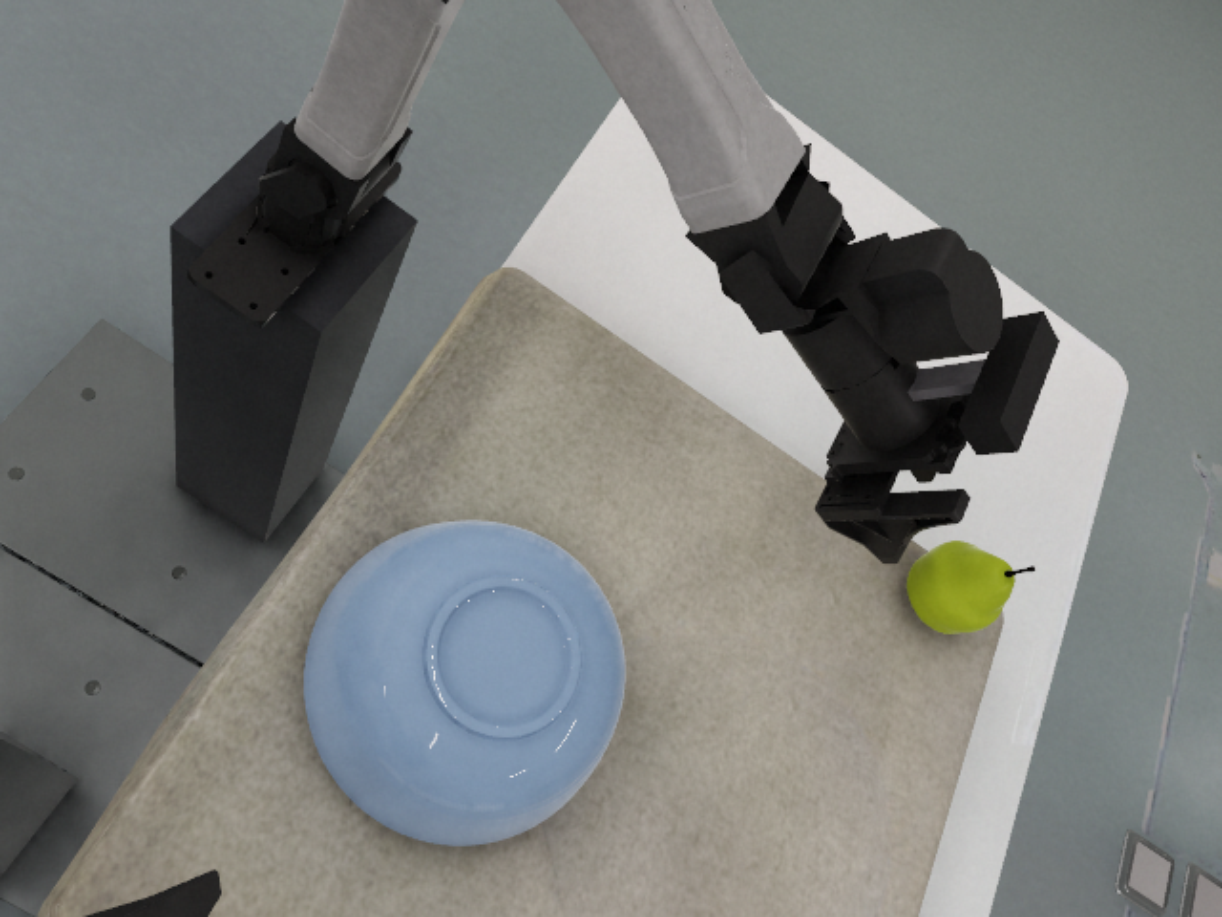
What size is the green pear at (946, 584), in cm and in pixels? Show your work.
True span ~ 7.2 cm
Edges: (909, 571), (1003, 605)
Span in pixels = sqrt((1003 - 909)**2 + (605 - 571)**2) = 100 px
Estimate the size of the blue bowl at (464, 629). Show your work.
True span ~ 18.8 cm
Edges: (347, 796), (580, 563)
Span in pixels = sqrt((580 - 347)**2 + (796 - 563)**2) = 330 px
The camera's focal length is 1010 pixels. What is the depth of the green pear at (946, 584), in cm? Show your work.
Depth = focal length * true span / span in pixels = 1010 * 7.2 / 100 = 72.7 cm
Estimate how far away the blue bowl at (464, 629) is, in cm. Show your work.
Depth = focal length * true span / span in pixels = 1010 * 18.8 / 330 = 57.5 cm
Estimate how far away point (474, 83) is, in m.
1.80
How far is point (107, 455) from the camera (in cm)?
135.6
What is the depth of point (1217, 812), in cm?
189.4
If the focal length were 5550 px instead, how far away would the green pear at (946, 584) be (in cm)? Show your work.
Depth = focal length * true span / span in pixels = 5550 * 7.2 / 100 = 399.6 cm
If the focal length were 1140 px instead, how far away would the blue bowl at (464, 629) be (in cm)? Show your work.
Depth = focal length * true span / span in pixels = 1140 * 18.8 / 330 = 64.9 cm
